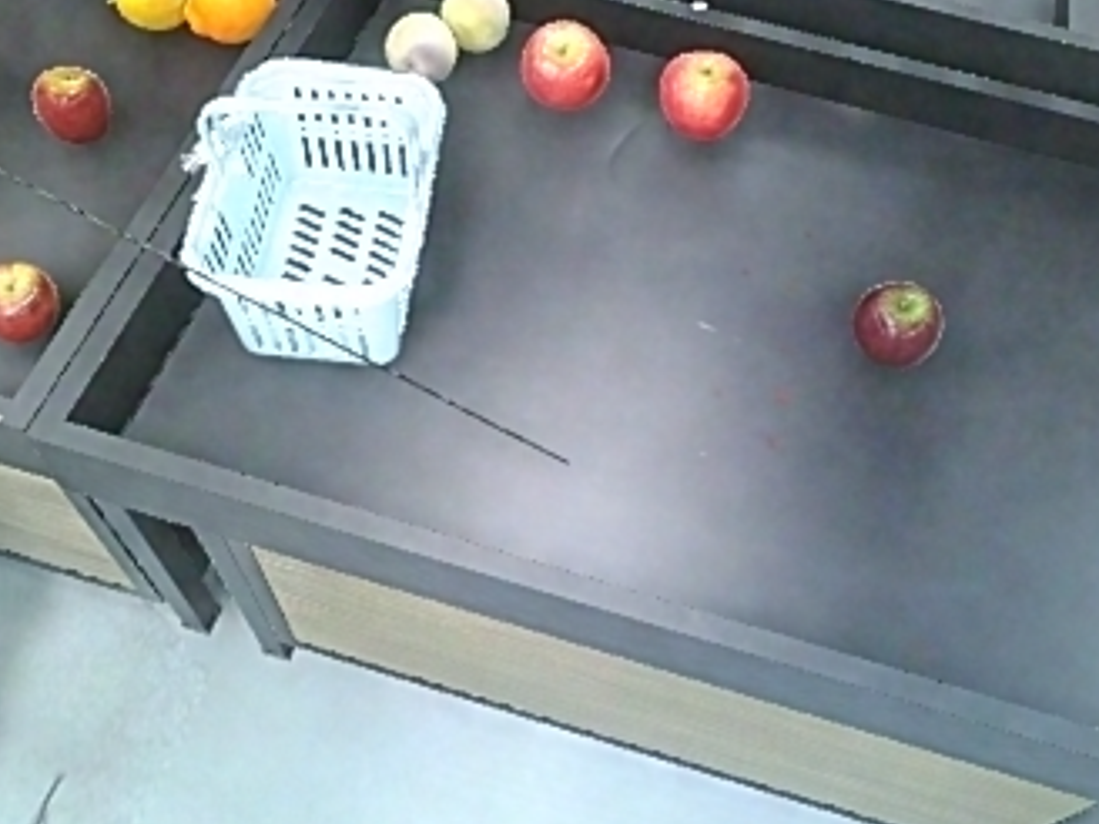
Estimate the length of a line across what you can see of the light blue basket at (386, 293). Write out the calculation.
Actual size ≈ 28.9 cm
Opposite edges: (291, 354), (320, 63)
Size in pixels = √((320 - 291)² + (354 - 63)²) = 292 px
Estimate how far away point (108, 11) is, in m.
1.380
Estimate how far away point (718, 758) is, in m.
1.487
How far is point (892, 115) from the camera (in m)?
1.380
